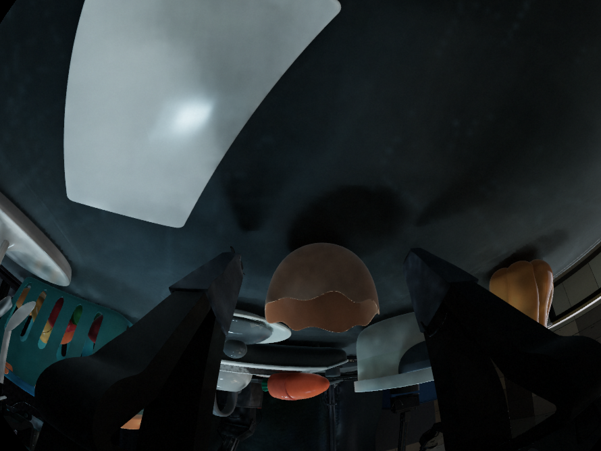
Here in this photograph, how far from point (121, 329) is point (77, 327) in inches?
2.12

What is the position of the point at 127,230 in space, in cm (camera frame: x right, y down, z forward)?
(-8.1, 0.3, 9.9)

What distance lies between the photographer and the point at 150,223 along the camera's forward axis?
0.094m

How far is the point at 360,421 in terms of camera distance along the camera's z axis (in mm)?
771

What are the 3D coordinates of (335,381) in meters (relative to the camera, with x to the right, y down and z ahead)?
(0.075, 0.351, 0.485)

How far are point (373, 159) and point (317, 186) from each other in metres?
0.019

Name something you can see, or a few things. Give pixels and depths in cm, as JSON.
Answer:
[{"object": "white utensil stand", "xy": [38, 253], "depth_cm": 11.3}, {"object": "cleaver", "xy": [196, 24], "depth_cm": 3.6}, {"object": "brown rounded toy", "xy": [331, 302], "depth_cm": 11.2}, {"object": "orange carrot", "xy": [275, 380], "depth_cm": 24.3}]

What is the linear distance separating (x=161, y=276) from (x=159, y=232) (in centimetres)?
5.1

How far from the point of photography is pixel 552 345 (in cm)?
2.9

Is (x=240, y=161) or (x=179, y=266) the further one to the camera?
(x=179, y=266)

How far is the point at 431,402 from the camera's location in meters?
1.328

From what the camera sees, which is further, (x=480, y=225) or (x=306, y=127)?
(x=480, y=225)

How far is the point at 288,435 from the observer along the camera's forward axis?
0.645 metres

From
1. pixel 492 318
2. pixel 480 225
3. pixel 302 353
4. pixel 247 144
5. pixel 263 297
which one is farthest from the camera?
pixel 302 353

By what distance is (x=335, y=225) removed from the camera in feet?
0.305

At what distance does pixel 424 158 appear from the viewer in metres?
0.067

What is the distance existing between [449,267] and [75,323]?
35.4 cm

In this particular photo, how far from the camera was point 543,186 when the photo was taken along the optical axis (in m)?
0.071
